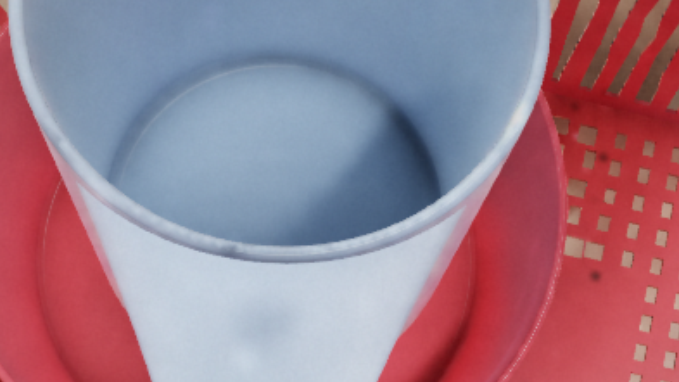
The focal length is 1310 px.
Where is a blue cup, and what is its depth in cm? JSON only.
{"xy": [330, 128], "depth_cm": 29.1}
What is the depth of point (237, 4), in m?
0.27
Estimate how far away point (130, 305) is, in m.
0.19
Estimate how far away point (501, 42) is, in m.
0.22
